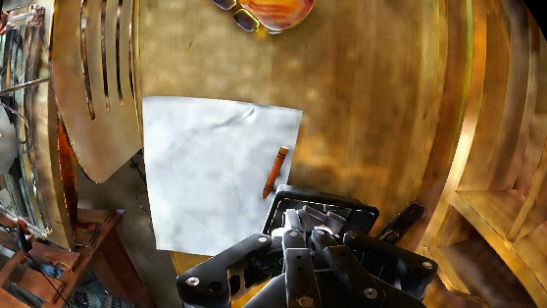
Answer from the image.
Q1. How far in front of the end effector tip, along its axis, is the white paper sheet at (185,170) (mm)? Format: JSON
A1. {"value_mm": 150}

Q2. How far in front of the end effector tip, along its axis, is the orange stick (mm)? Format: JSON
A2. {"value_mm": 148}

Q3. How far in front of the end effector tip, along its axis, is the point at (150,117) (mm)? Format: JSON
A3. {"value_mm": 129}

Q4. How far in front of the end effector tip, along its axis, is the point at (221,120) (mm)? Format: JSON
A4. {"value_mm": 133}

